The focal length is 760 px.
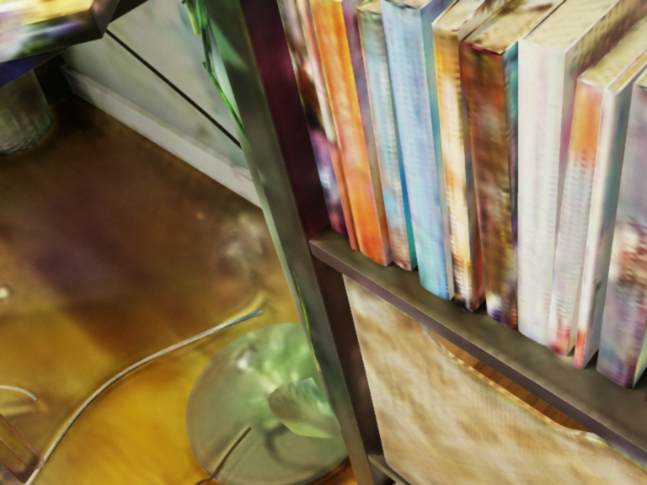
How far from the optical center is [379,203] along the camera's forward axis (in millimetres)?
491

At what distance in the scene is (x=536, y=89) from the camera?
0.34 meters

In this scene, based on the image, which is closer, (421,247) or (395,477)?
(421,247)

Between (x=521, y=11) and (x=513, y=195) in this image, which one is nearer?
(x=521, y=11)

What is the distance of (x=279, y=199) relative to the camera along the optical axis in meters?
0.55

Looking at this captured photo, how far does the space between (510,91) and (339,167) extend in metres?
0.16

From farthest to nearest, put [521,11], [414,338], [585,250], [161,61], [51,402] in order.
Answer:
[161,61] → [51,402] → [414,338] → [585,250] → [521,11]

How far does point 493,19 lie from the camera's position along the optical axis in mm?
355

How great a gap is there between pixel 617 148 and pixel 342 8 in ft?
0.50

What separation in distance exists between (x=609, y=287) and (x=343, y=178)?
182 millimetres

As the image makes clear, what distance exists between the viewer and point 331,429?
2.354 feet

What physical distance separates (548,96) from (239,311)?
1200 millimetres

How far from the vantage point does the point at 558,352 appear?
1.517ft

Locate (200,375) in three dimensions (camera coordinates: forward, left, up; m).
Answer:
(1.368, 0.223, -0.240)

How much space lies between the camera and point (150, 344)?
4.820ft

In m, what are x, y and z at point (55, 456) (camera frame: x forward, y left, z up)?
(1.340, 0.475, -0.380)

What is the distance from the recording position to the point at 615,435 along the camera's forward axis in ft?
1.40
